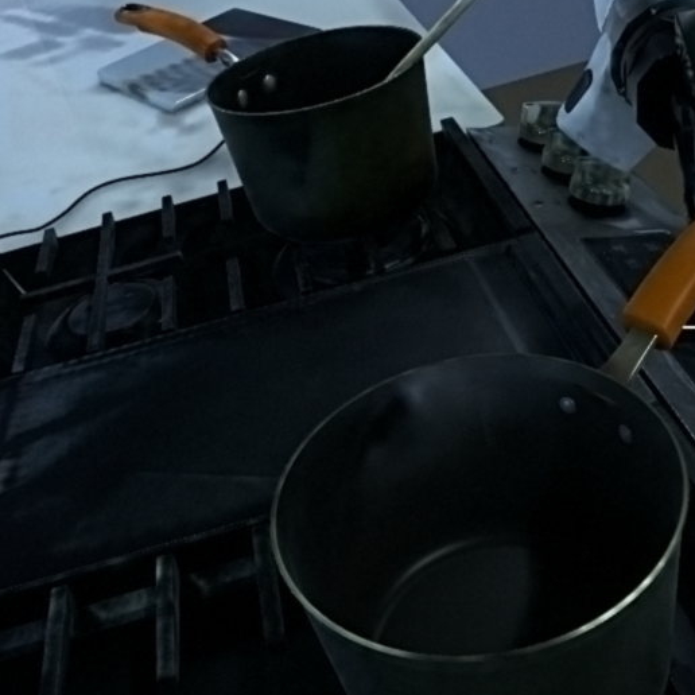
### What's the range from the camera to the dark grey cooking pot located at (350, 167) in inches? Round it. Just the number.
30

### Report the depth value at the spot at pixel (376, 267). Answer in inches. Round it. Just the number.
30

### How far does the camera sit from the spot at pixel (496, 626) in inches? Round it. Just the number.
19

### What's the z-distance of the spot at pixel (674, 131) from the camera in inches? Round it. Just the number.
23

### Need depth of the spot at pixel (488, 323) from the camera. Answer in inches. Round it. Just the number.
27

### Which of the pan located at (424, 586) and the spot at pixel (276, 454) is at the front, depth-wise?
pan located at (424, 586)

